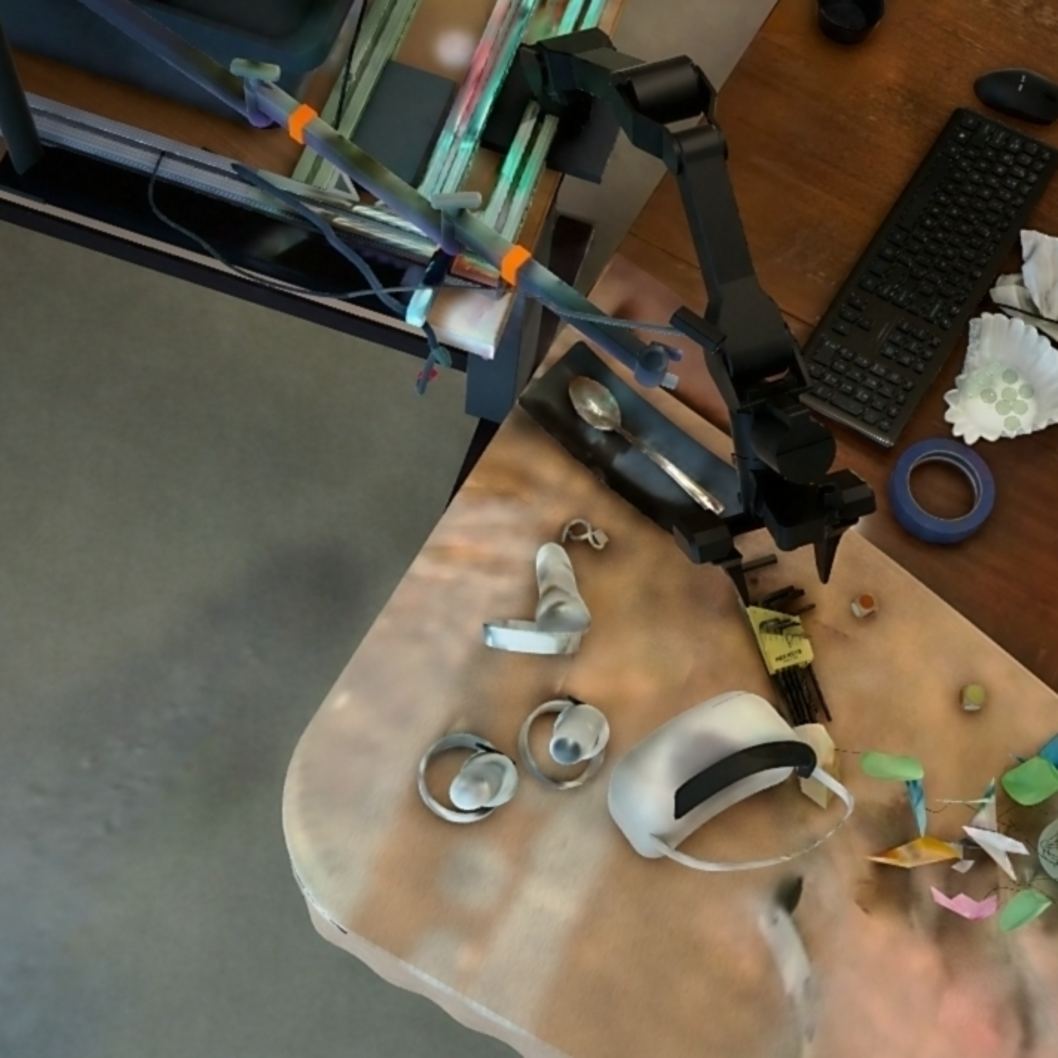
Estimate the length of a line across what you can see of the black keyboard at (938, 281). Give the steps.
Actual size ≈ 14.1 cm
Edges: (872, 239), (977, 306)
Size in the image = √((977 − 872)² + (306 − 239)²) = 125 px
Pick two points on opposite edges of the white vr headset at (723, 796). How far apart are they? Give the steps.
Actual size ≈ 18.0 cm
Edges: (644, 856), (799, 740)
Size in the image = √((799 − 644)² + (856 − 740)²) = 194 px
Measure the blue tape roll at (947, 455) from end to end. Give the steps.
Actual size ≈ 10.8 cm
Edges: (898, 462), (984, 519)
Size in the image = √((984 − 898)² + (519 − 462)²) = 103 px
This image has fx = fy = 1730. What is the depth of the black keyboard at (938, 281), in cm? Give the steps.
Depth = focal length × actual size / size in the image = 1730 × 14.1 / 125 = 195.1 cm
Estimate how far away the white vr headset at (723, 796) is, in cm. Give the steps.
Depth = focal length × actual size / size in the image = 1730 × 18.0 / 194 = 160.5 cm
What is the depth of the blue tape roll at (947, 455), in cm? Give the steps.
Depth = focal length × actual size / size in the image = 1730 × 10.8 / 103 = 181.4 cm
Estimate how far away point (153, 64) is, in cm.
181.4
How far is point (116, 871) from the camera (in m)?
2.329
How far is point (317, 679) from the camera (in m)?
2.466
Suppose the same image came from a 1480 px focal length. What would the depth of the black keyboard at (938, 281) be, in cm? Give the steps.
Depth = focal length × actual size / size in the image = 1480 × 14.1 / 125 = 166.9 cm
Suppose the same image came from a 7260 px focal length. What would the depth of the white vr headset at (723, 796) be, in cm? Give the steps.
Depth = focal length × actual size / size in the image = 7260 × 18.0 / 194 = 673.6 cm
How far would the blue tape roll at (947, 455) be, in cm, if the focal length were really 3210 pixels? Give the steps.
Depth = focal length × actual size / size in the image = 3210 × 10.8 / 103 = 336.6 cm
